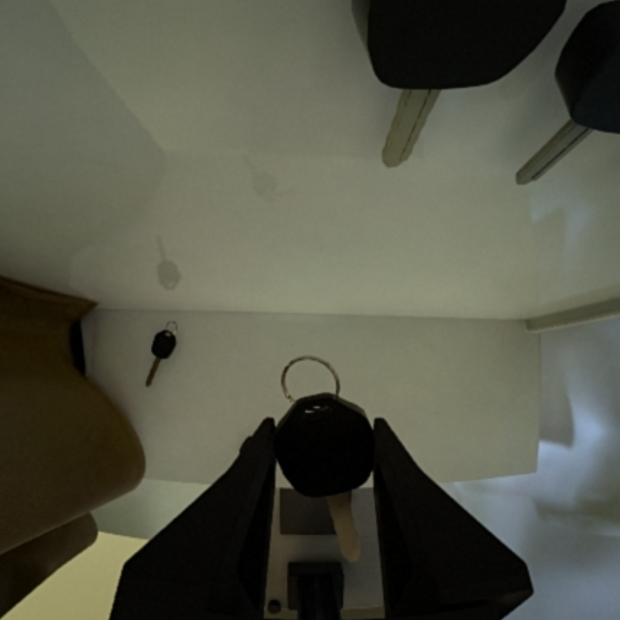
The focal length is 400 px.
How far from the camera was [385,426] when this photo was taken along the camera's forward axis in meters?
0.12

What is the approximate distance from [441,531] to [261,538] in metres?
0.06

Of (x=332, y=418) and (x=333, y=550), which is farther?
(x=333, y=550)

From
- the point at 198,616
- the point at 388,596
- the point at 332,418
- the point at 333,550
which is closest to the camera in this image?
the point at 198,616

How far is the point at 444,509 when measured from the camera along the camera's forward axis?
78mm

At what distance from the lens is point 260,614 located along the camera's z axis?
0.313ft

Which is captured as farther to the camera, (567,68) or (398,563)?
(398,563)

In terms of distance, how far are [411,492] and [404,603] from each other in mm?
29

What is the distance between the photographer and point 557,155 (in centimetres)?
8.8

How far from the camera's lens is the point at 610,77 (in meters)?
0.05

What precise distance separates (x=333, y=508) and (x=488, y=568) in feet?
0.28

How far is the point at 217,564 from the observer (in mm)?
63

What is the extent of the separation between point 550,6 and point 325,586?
1141 millimetres

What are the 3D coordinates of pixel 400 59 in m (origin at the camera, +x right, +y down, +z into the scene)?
(0.014, -0.041, 0.056)

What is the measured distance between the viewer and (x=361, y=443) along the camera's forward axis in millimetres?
127

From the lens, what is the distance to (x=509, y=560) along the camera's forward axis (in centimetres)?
6.0

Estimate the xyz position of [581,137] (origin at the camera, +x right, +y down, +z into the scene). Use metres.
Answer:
(0.066, -0.043, 0.077)
